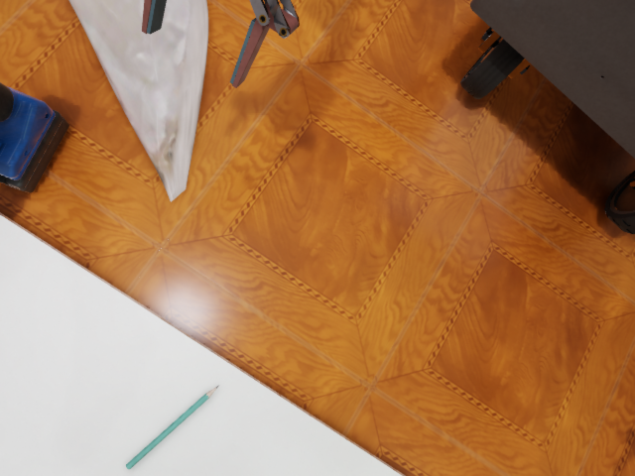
I'm trying to figure out if the green pencil located at (182, 418) or pixel (566, 211) is closer to the camera. Which?
1. pixel (566, 211)
2. the green pencil located at (182, 418)
2
I want to know how far pixel (502, 89) is from the camera.
1. 1667 millimeters
2. 793 millimeters
3. 377 millimeters
2
Can you see whether pixel (50, 359) or pixel (333, 4) is farther from the camera?
1. pixel (50, 359)
2. pixel (333, 4)
2
What distance separates pixel (56, 158) from the camera?
1. 993 millimeters
2. 626 millimeters
3. 1574 millimeters
4. 395 millimeters
2
Estimate the distance from the camera to pixel (269, 330).
1. 2596 millimeters
2. 647 millimeters
3. 323 millimeters
4. 1296 millimeters
2
Please determine how far apart pixel (50, 359) and the green pencil located at (182, 418) are.
1. 759 millimeters
2. 203 millimeters
3. 315 millimeters
4. 489 millimeters
2
What depth does the camera see pixel (297, 379) at?
1. 290 millimeters
2. 645 millimeters
3. 432 millimeters
2
